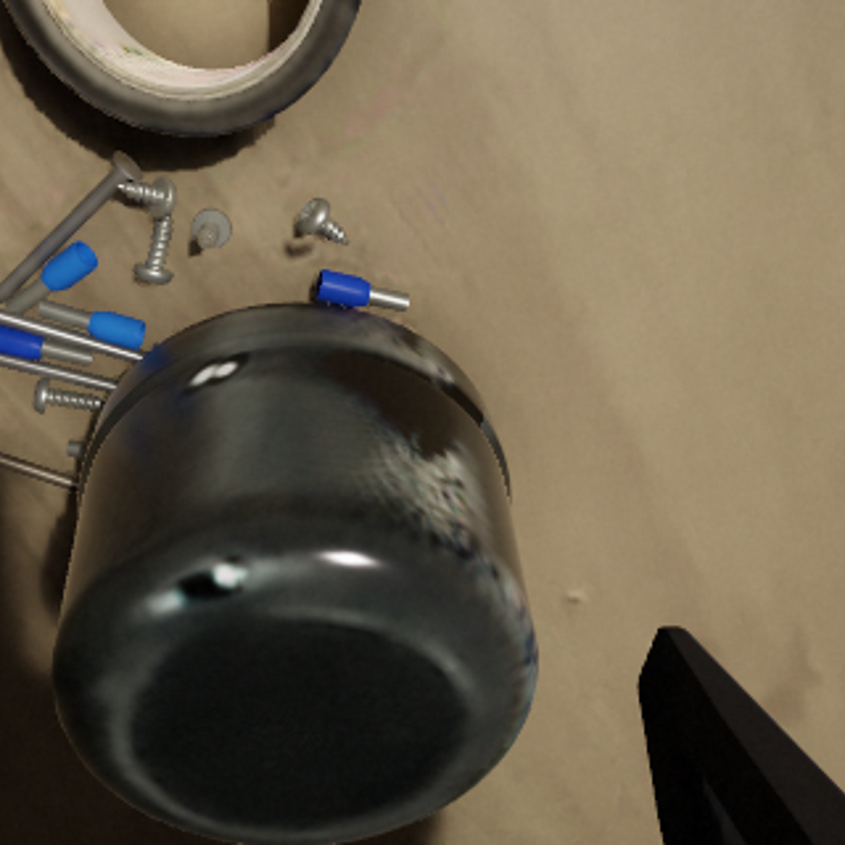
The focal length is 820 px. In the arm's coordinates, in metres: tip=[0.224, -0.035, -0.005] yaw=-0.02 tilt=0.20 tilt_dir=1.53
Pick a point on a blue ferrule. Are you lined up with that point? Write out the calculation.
Blue ferrule: at (51, 310)
Spot straight below the gripper: (321, 468)
Error right in the image: about -0.043 m
Error up in the image: about 0.032 m
Image right, in the arm's axes = (cos(yaw), sin(yaw)) = (cos(-0.02), sin(-0.02)) = (1.000, -0.020)
Image up, in the arm's axes = (-sin(yaw), cos(yaw)) = (0.020, 1.000)
Move = error right * image right + error up * image up = -0.043 * (1.000, -0.020) + 0.032 * (0.020, 1.000) = (-0.042, 0.033) m
New position = tip + move = (0.224, -0.035) + (-0.042, 0.033) = (0.182, -0.002) m
Length of the move = sqrt((-0.042)^2 + 0.033^2) = 0.053 m
Lined up (within 0.02 m)? 0.053 >= 0.02, so no
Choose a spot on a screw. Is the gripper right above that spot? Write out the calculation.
Screw: at (91, 402)
Spot straight below the gripper: (321, 468)
Error right in the image: about -0.038 m
Error up in the image: about 0.015 m
Image right, in the arm's axes = (cos(yaw), sin(yaw)) = (cos(-0.02), sin(-0.02)) = (1.000, -0.020)
Image up, in the arm's axes = (-sin(yaw), cos(yaw)) = (0.020, 1.000)
Move = error right * image right + error up * image up = -0.038 * (1.000, -0.020) + 0.015 * (0.020, 1.000) = (-0.038, 0.016) m
New position = tip + move = (0.224, -0.035) + (-0.038, 0.016) = (0.186, -0.019) m
Length of the move = sqrt((-0.038)^2 + 0.016^2) = 0.041 m
Lined up (within 0.02 m)? 0.041 >= 0.02, so no
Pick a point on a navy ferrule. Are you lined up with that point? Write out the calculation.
Navy ferrule: at (33, 344)
Spot straight below the gripper: (321, 468)
Error right in the image: about -0.046 m
Error up in the image: about 0.027 m
Image right, in the arm's axes = (cos(yaw), sin(yaw)) = (cos(-0.02), sin(-0.02)) = (1.000, -0.020)
Image up, in the arm's axes = (-sin(yaw), cos(yaw)) = (0.020, 1.000)
Move = error right * image right + error up * image up = -0.046 * (1.000, -0.020) + 0.027 * (0.020, 1.000) = (-0.045, 0.028) m
New position = tip + move = (0.224, -0.035) + (-0.045, 0.028) = (0.179, -0.007) m
Length of the move = sqrt((-0.045)^2 + 0.028^2) = 0.053 m
Lined up (within 0.02 m)? 0.053 >= 0.02, so no
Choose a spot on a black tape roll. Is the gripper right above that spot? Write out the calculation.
Black tape roll: at (91, 35)
Spot straight below the gripper: (321, 468)
Error right in the image: about -0.026 m
Error up in the image: about 0.073 m
Image right, in the arm's axes = (cos(yaw), sin(yaw)) = (cos(-0.02), sin(-0.02)) = (1.000, -0.020)
Image up, in the arm's axes = (-sin(yaw), cos(yaw)) = (0.020, 1.000)
Move = error right * image right + error up * image up = -0.026 * (1.000, -0.020) + 0.073 * (0.020, 1.000) = (-0.025, 0.074) m
New position = tip + move = (0.224, -0.035) + (-0.025, 0.074) = (0.199, 0.039) m
Length of the move = sqrt((-0.025)^2 + 0.074^2) = 0.078 m
Lined up (within 0.02 m)? 0.078 >= 0.02, so no
